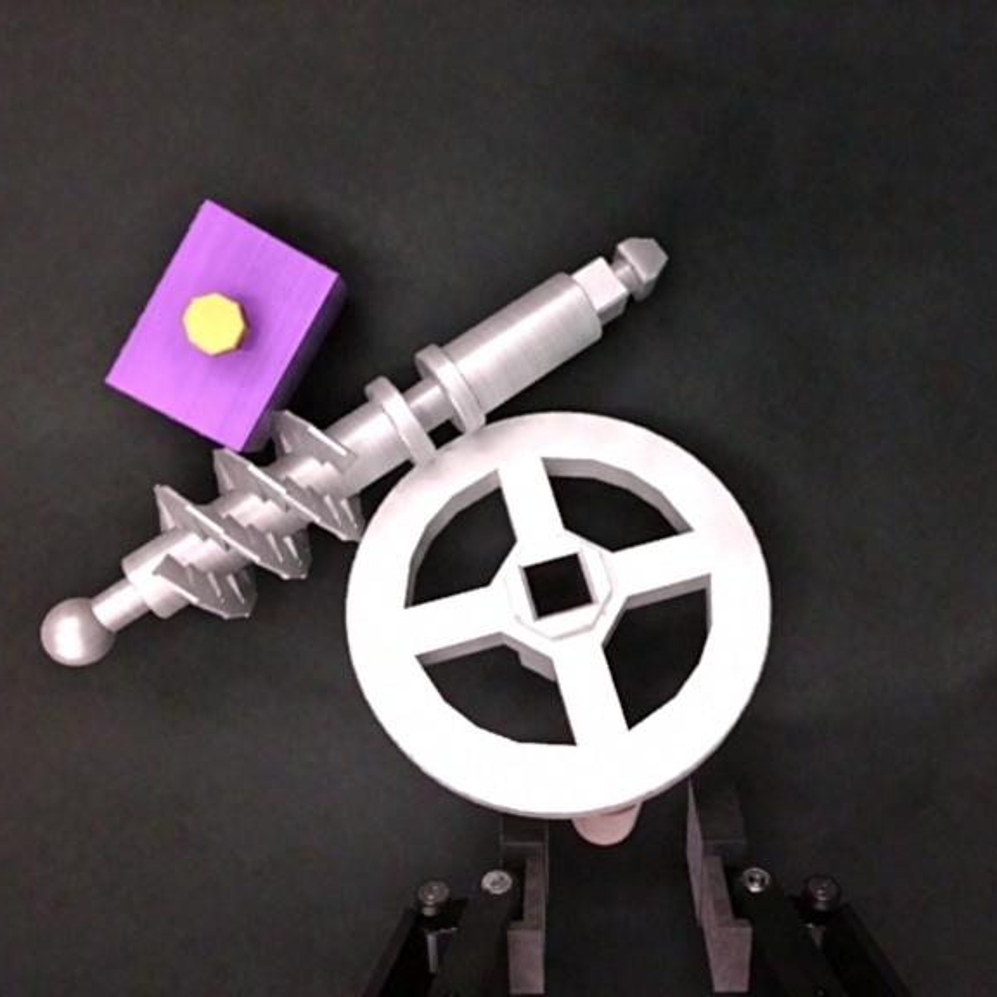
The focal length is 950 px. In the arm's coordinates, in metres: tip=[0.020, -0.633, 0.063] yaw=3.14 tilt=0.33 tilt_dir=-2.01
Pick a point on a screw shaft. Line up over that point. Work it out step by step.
Screw shaft: pixel (542, 331)
Spot straight below the gripper: (603, 789)
Gap right in the picture: about -0.012 m
Gap up in the picture: about 0.090 m
Picture right, in the arm's axes = (cos(yaw), sin(yaw)) = (cos(3.14), sin(3.14)) = (-1.000, 0.002)
Picture up, in the arm's axes = (-sin(yaw), cos(yaw)) = (-0.002, -1.000)
Move = gap right * picture right + gap up * picture up = -0.012 * (-1.000, 0.002) + 0.090 * (-0.002, -1.000) = (0.012, -0.090) m
Target = tip + move = (0.020, -0.633) + (0.012, -0.090) = (0.032, -0.723) m
Distance to move = sqrt(0.012^2 + (-0.090)^2) = 0.091 m
Lined up before moving (within 0.02 m)? 0.091 >= 0.02, so no
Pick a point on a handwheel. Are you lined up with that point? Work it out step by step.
Handwheel: pixel (551, 606)
Spot straight below the gripper: (603, 789)
Gap right in the picture: about -0.011 m
Gap up in the picture: about 0.039 m
Picture right, in the arm's axes = (cos(yaw), sin(yaw)) = (cos(3.14), sin(3.14)) = (-1.000, 0.002)
Picture up, in the arm's axes = (-sin(yaw), cos(yaw)) = (-0.002, -1.000)
Move = gap right * picture right + gap up * picture up = -0.011 * (-1.000, 0.002) + 0.039 * (-0.002, -1.000) = (0.011, -0.039) m
Target = tip + move = (0.020, -0.633) + (0.011, -0.039) = (0.031, -0.672) m
Distance to move = sqrt(0.011^2 + (-0.039)^2) = 0.041 m
Lined up (within 0.02 m)? 0.041 >= 0.02, so no
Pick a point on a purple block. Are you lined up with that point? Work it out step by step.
Purple block: pixel (224, 331)
Spot straight below the gripper: (603, 789)
Gap right in the picture: about -0.063 m
Gap up in the picture: about 0.089 m
Picture right, in the arm's axes = (cos(yaw), sin(yaw)) = (cos(3.14), sin(3.14)) = (-1.000, 0.002)
Picture up, in the arm's axes = (-sin(yaw), cos(yaw)) = (-0.002, -1.000)
Move = gap right * picture right + gap up * picture up = -0.063 * (-1.000, 0.002) + 0.089 * (-0.002, -1.000) = (0.063, -0.089) m
Target = tip + move = (0.020, -0.633) + (0.063, -0.089) = (0.083, -0.722) m
Distance to move = sqrt(0.063^2 + (-0.089)^2) = 0.109 m
Lined up (within 0.02 m)? 0.109 >= 0.02, so no
